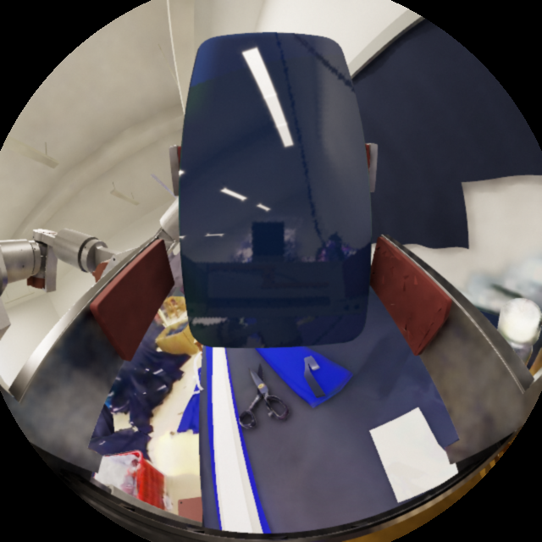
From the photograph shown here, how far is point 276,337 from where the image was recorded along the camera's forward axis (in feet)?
0.26

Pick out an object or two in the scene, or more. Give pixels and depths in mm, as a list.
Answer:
- long blue strip (210, 391): 549 mm
- white paper sheet (413, 443): 184 mm
- long white strip (237, 443): 334 mm
- black scissors (262, 389): 473 mm
- folded blue cloth (328, 376): 424 mm

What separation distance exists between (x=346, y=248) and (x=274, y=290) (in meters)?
0.03

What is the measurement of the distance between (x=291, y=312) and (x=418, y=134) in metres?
0.48

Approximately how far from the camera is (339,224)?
7.2 centimetres

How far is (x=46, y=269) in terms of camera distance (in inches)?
12.07

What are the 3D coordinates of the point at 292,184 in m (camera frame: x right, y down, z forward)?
(0.008, -0.031, 0.069)

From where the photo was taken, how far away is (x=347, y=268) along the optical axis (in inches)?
2.93

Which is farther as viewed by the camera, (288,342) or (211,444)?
(211,444)

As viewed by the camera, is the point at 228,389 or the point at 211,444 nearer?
the point at 211,444

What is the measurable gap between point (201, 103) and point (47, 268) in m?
0.62

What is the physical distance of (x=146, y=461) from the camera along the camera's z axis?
746 mm

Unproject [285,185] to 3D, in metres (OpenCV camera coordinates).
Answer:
(0.005, -0.031, 0.069)

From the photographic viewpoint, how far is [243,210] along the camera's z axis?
0.231ft

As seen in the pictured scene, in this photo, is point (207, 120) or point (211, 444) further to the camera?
point (211, 444)

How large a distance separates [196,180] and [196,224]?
17 mm

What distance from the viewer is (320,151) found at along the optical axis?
0.07m

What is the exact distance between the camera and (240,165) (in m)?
0.07
